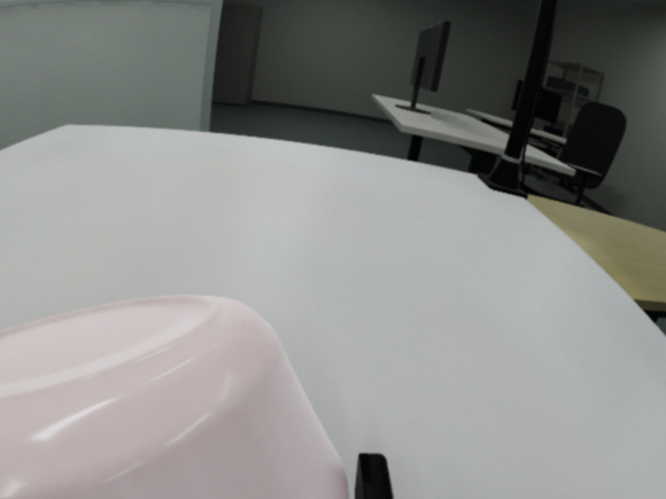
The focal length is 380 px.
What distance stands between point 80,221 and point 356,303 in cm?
22.3

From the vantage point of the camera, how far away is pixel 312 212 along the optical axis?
1.093ft

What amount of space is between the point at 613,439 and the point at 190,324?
20.6cm

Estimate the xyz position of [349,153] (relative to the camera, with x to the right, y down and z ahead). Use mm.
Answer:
(26, -148, 567)

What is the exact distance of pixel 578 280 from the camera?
0.301 metres

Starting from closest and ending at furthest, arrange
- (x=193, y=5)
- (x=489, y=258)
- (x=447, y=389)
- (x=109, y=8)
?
(x=447, y=389) → (x=489, y=258) → (x=109, y=8) → (x=193, y=5)

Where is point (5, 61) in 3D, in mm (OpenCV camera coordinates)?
(-868, -501, 639)

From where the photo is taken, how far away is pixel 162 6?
862mm

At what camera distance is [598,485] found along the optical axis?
0.382ft

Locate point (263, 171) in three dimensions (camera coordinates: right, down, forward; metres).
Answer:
(-0.079, -0.089, 0.420)

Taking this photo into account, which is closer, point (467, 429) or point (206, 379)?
point (206, 379)

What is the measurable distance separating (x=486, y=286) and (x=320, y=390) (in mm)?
164

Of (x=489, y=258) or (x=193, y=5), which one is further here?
(x=193, y=5)

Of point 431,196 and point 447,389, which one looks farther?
point 431,196

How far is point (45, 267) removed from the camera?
194 mm

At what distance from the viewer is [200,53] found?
3.331ft

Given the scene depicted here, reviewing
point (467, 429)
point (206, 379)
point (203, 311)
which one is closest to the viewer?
point (206, 379)

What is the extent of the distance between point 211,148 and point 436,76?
1.420m

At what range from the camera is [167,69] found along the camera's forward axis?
3.196 feet

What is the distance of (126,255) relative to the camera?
0.737 feet

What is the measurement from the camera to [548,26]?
42.6 centimetres

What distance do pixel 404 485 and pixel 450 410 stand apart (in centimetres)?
4.8

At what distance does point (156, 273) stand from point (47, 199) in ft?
0.593
